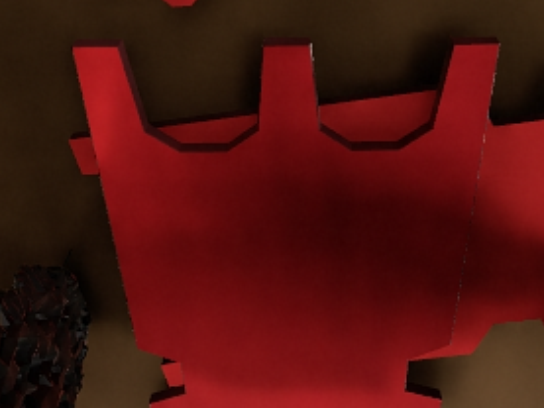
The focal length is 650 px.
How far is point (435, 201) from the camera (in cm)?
8.9
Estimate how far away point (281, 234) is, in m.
0.09
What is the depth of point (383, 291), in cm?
9.8
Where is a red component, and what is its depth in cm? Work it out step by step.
Pixel: (315, 263)
Edges: (113, 239), (468, 235)
Size in pixels = √((468 - 113)² + (239 - 235)²) = 355 px
Physical size ≈ 5.0 cm
Distance from the camera = focal length · physical size / size in pixels = 650 · 5.0 / 355 = 9.2 cm
